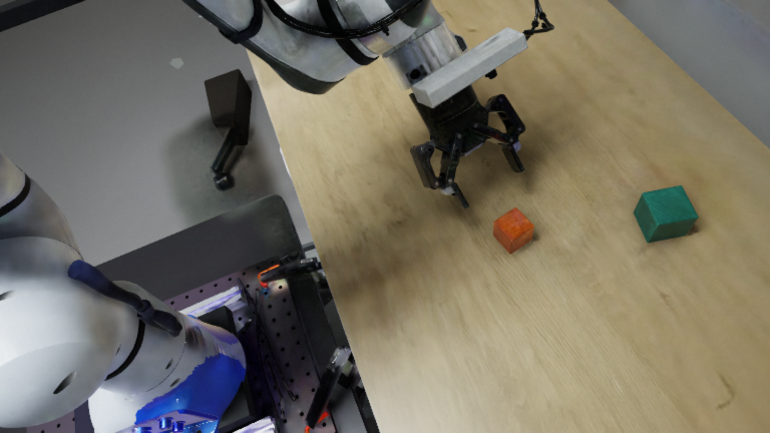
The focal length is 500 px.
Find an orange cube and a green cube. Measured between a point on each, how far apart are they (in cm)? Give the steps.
Orange cube: at (507, 235), depth: about 66.8 cm
Green cube: at (677, 207), depth: about 63.5 cm
Gap in the image plane: about 20.9 cm
Depth gap = 66.8 - 63.5 = 3.3 cm
Straight-line distance = sqrt(gap in the image plane^2 + depth gap^2) = sqrt(20.9^2 + 3.3^2) = 21.2 cm
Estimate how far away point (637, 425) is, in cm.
56.5
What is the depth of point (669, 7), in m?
1.247
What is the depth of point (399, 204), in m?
0.769
